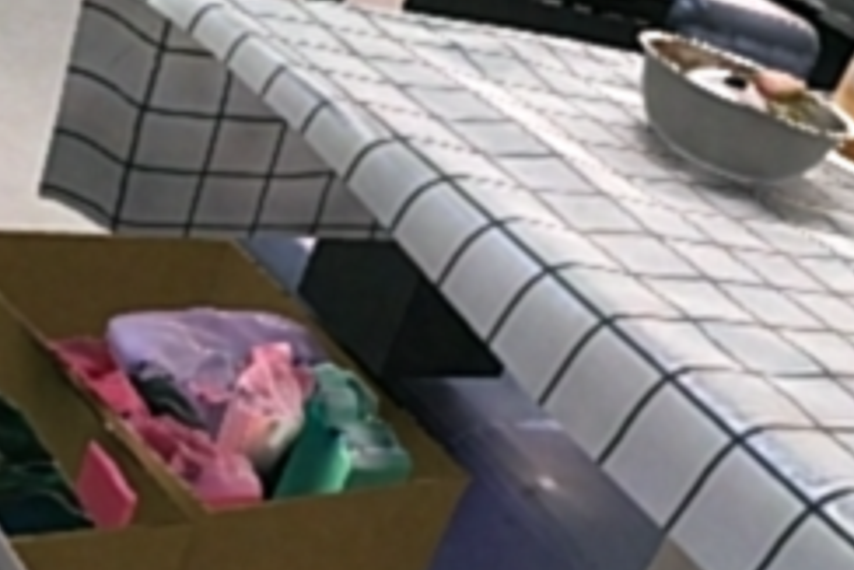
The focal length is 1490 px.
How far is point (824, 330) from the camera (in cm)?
65.3
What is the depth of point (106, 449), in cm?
107.7
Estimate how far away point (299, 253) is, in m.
1.432
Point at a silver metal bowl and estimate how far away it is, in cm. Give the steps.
Location: (708, 110)
Opposite edges: (641, 71), (821, 161)
Apparent size = sqrt((821 - 641)^2 + (161 - 71)^2) = 201 px
Real size: about 11.0 cm
Distance = focal length * real size / apparent size = 1490 * 11.0 / 201 = 81.5 cm
